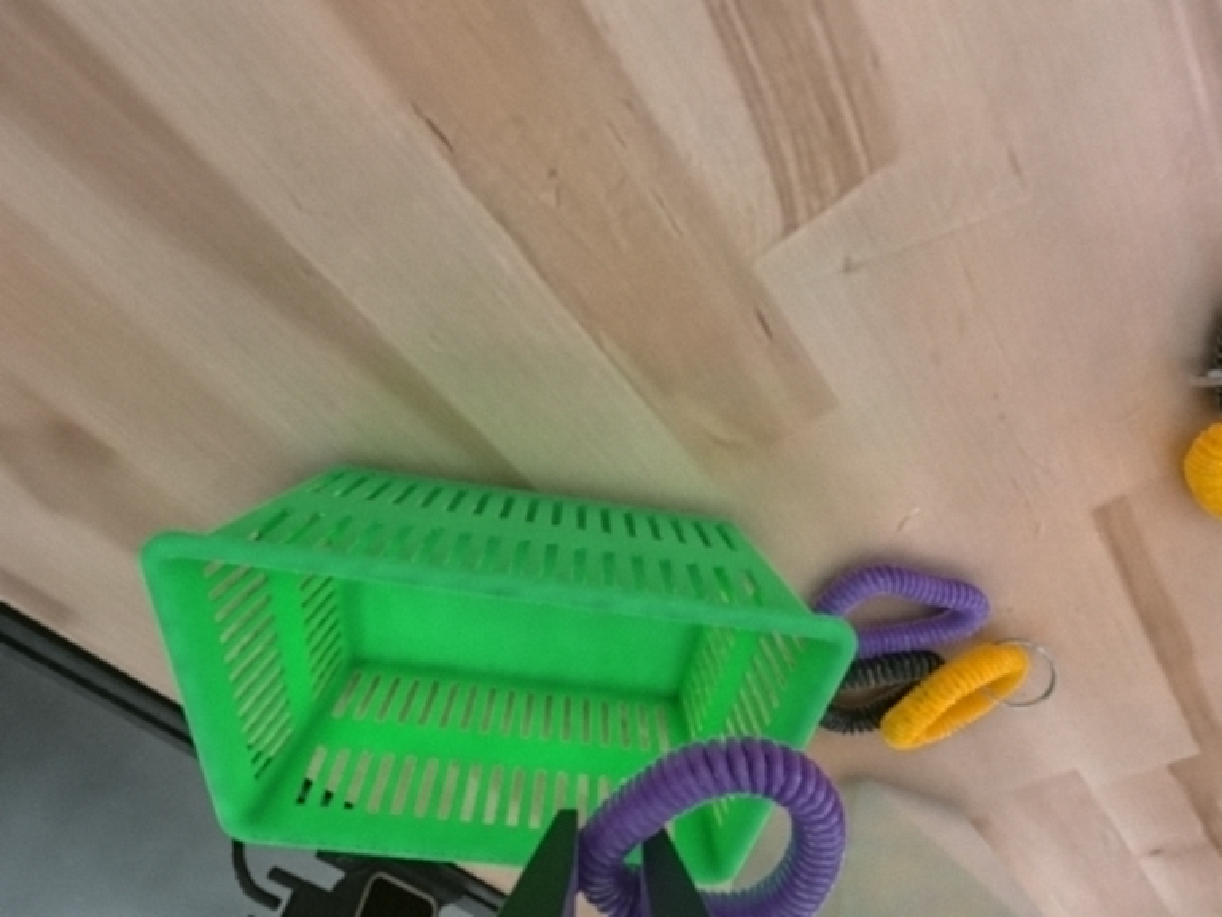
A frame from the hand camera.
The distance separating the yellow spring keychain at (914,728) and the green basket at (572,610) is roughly 12 cm.
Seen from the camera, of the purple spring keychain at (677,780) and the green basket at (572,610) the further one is the green basket.
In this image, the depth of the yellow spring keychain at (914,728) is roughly 19 cm.
